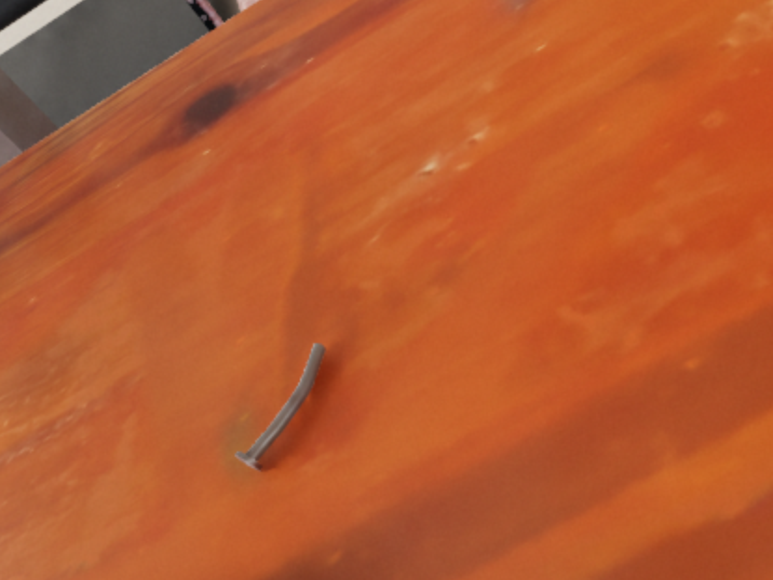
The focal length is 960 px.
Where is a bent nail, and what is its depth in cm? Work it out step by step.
Location: (295, 400)
Edge pixels: (246, 464), (324, 347)
Size in the image = √((324 − 246)² + (464 − 347)²) = 141 px
True size ≈ 2.2 cm
Distance from the camera = focal length × true size / size in the image = 960 × 2.2 / 141 = 15.0 cm
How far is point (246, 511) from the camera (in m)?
0.136
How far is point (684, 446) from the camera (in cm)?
11.0
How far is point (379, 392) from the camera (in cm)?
13.8
